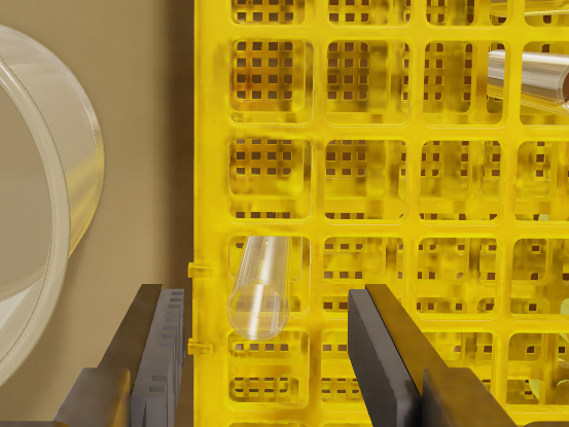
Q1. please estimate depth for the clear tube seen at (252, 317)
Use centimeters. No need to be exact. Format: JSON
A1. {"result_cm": 22}

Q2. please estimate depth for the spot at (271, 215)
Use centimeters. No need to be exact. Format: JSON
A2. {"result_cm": 28}

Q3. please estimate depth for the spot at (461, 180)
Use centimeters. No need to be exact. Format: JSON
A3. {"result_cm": 28}

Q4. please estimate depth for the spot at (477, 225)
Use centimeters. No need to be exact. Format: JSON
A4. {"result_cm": 22}

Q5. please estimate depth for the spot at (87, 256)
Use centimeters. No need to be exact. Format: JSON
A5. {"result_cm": 28}

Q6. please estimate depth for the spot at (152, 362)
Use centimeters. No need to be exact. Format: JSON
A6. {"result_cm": 14}

